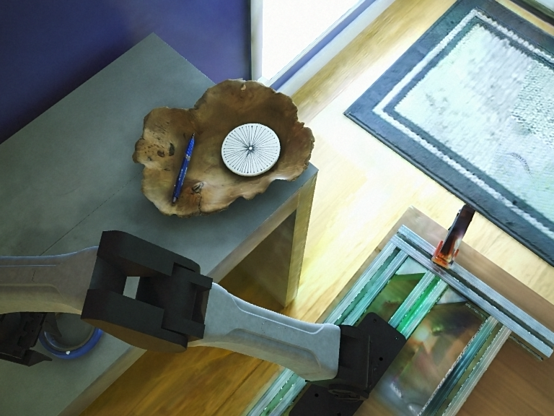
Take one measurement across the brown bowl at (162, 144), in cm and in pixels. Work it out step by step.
Real size ~ 29.1 cm
Edges: (142, 177), (297, 116)
Size in the image = sqrt((297 - 142)**2 + (177 - 116)**2) = 167 px
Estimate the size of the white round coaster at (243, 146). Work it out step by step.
Real size ~ 10.4 cm
Edges: (221, 149), (279, 149)
Size in the image = 279 - 221 = 58 px
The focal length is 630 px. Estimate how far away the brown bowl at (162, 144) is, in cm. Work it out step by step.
Depth = focal length * real size / size in the image = 630 * 29.1 / 167 = 109.8 cm
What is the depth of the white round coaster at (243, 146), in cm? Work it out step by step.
Depth = focal length * real size / size in the image = 630 * 10.4 / 58 = 113.0 cm
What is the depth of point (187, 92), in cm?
118.2
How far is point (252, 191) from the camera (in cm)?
105.5
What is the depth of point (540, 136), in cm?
204.4
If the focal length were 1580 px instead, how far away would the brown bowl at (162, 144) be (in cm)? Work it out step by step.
Depth = focal length * real size / size in the image = 1580 * 29.1 / 167 = 275.3 cm
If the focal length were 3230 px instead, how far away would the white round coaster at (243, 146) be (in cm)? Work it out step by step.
Depth = focal length * real size / size in the image = 3230 * 10.4 / 58 = 579.2 cm
